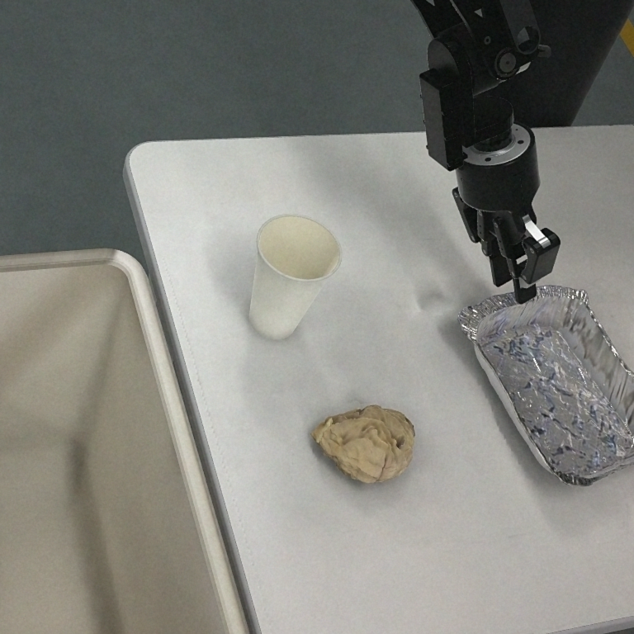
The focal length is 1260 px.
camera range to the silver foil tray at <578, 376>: 1.26m
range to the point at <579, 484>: 1.13m
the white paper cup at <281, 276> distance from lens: 1.11m
